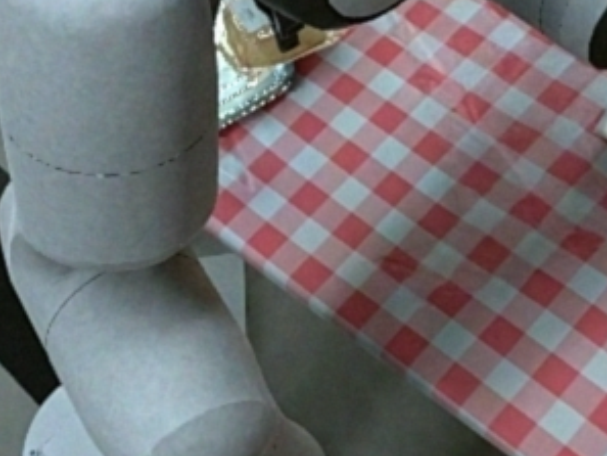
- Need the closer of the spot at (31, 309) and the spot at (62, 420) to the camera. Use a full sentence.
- Comparing the spot at (31, 309) with the spot at (62, 420), the nearer to the camera is the spot at (31, 309).
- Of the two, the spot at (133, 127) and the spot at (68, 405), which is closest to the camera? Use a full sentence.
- From the camera's viewpoint, the closer of the spot at (133, 127) and the spot at (68, 405) is the spot at (133, 127).
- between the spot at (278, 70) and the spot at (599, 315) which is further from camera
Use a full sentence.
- Between the spot at (278, 70) and the spot at (599, 315), the one lying at greater depth is the spot at (278, 70).
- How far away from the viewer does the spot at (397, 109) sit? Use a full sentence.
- Seen from the camera, the spot at (397, 109) lies at a depth of 1.25 m.
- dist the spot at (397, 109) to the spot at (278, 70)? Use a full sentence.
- The distance from the spot at (397, 109) to the spot at (278, 70) is 0.14 m.
